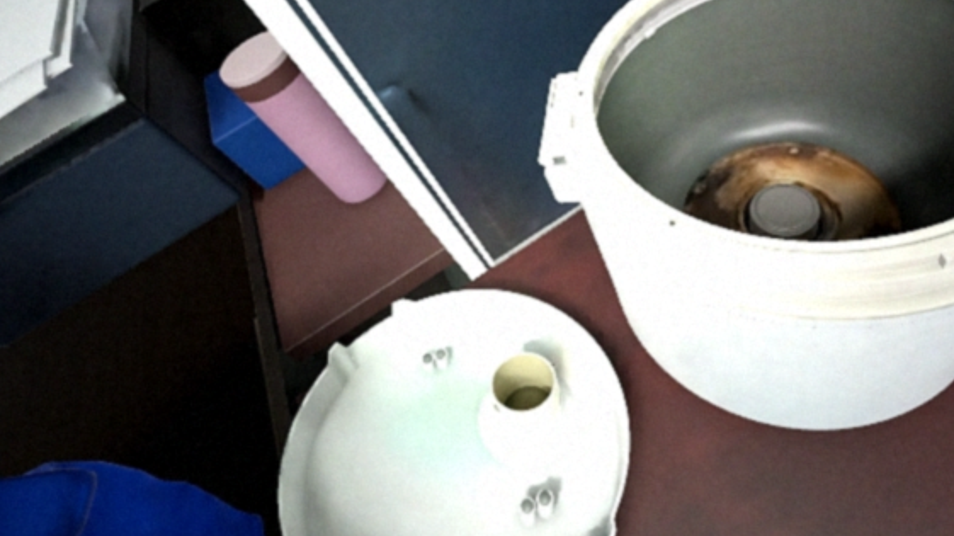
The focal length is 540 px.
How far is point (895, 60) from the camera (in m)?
0.292
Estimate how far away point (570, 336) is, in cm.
37.8
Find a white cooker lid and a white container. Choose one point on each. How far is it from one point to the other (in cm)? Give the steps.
White cooker lid: at (454, 494), depth: about 33.4 cm
White container: at (791, 281), depth: about 17.6 cm
Difference in the image plane: about 20.5 cm
Depth difference = 33.4 - 17.6 = 15.8 cm
Distance = sqrt(difference in the image plane^2 + depth difference^2) = sqrt(20.5^2 + 15.8^2) = 25.9 cm
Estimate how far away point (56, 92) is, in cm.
45.0
